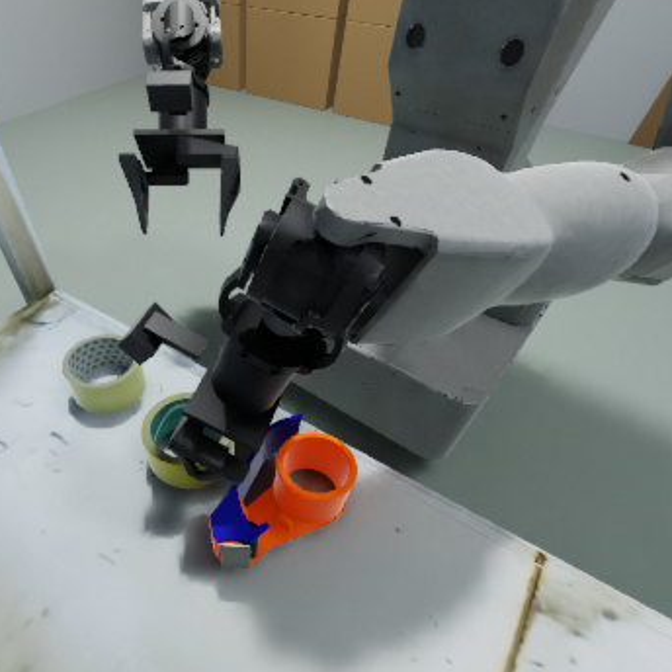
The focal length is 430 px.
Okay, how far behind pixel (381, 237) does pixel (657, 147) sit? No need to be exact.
13in
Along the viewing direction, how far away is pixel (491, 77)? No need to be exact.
26in
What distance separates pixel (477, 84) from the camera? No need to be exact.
26in
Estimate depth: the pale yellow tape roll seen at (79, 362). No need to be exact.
18in
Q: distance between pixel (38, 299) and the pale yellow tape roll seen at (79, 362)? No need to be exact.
8in
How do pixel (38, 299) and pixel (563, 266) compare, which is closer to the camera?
pixel (563, 266)
